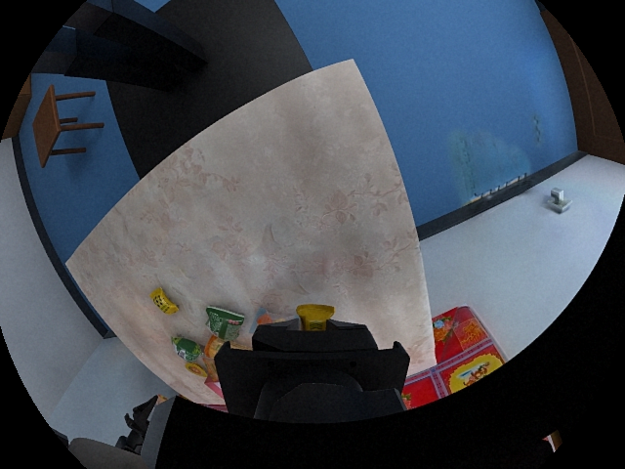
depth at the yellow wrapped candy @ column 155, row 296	27.5 cm.
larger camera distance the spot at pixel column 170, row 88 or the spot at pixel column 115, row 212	The spot at pixel column 170, row 88.
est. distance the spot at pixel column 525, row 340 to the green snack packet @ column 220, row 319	57.0 cm.
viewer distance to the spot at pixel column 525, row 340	27.2 cm.
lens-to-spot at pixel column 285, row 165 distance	21.5 cm.
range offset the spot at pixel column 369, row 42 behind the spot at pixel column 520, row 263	14.4 cm.
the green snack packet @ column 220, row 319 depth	27.0 cm.
